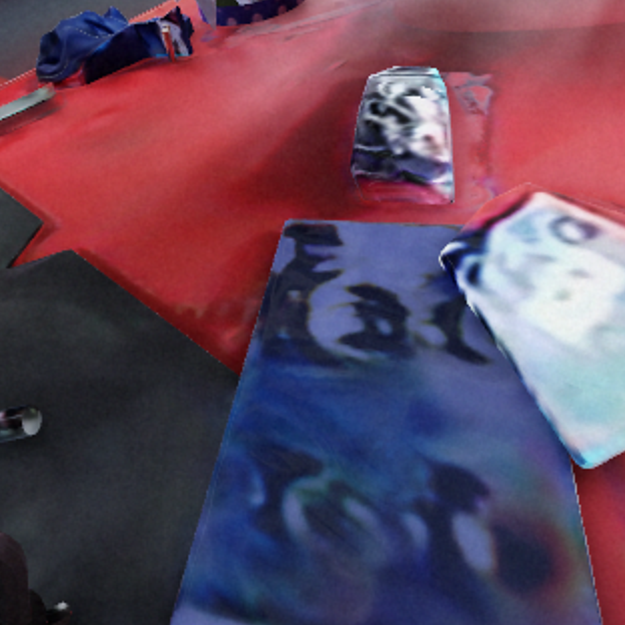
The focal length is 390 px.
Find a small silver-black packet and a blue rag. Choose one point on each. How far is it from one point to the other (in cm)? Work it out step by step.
Small silver-black packet: pixel (407, 161), depth ≈ 21.7 cm
Blue rag: pixel (71, 41), depth ≈ 36.7 cm
Offset across the image ≈ 31.6 cm
Depth offset = 36.7 − 21.7 = 15.0 cm
Distance = √(offset across the image² + depth offset²) = √(31.6² + 15.0²) = 35.0 cm
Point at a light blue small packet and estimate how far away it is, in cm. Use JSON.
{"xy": [577, 269], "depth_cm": 15.5}
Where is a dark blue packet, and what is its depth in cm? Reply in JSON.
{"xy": [347, 511], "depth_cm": 11.9}
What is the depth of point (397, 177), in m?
0.21
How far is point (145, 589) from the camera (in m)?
0.12
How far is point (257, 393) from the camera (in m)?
0.15
